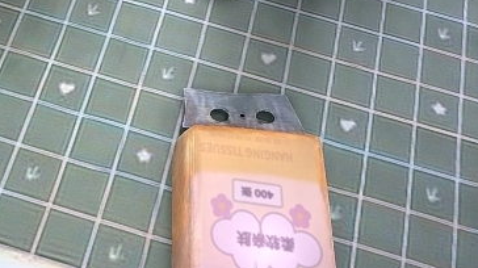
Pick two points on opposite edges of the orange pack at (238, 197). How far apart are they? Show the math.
Real span ~ 14.2 cm
Edge pixels: (172, 197), (328, 197)
Span in pixels = 328 - 172 = 156 px
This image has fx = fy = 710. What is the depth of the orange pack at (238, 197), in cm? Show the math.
Depth = focal length * real span / span in pixels = 710 * 14.2 / 156 = 64.6 cm
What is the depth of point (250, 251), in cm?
60.5
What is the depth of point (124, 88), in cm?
73.4
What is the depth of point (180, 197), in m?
0.651
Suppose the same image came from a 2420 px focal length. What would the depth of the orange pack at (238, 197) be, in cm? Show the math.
Depth = focal length * real span / span in pixels = 2420 * 14.2 / 156 = 220.3 cm
